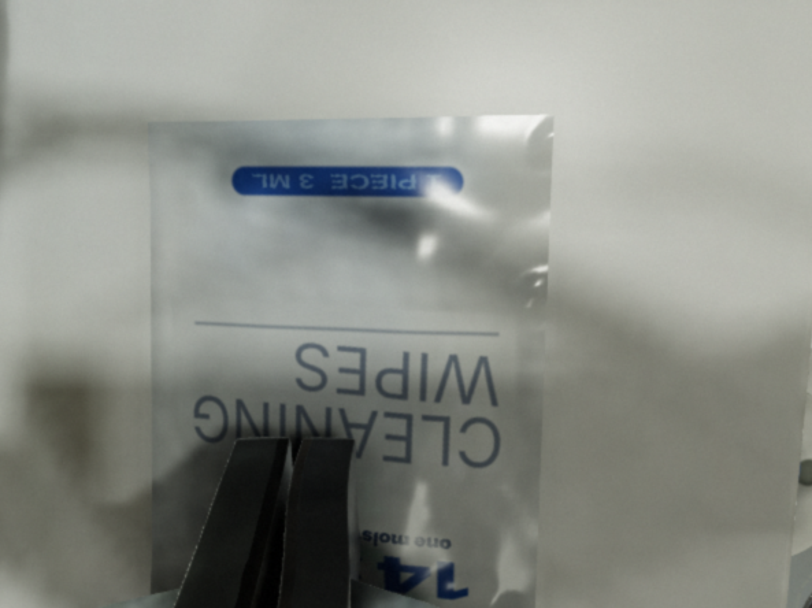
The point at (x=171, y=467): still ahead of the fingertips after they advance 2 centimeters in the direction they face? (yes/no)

No

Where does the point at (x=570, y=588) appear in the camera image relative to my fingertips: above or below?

Below

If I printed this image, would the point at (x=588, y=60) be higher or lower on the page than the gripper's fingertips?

Higher

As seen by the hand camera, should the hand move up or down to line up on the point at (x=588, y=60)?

up

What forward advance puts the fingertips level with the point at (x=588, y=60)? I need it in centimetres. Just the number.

1.5

